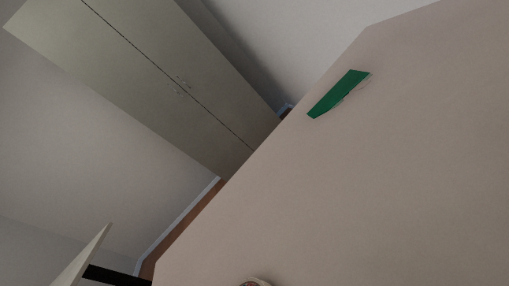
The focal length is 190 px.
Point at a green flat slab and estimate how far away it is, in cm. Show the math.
Position in the image: (354, 83)
Endpoints: (319, 115), (363, 71)
Size in the image = √((363 - 319)² + (115 - 71)²) = 62 px
Actual size ≈ 13.2 cm
Distance = focal length · actual size / size in the image = 190 · 13.2 / 62 = 40.5 cm
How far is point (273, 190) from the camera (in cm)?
37.4
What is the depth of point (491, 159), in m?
0.182
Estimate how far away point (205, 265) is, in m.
0.368
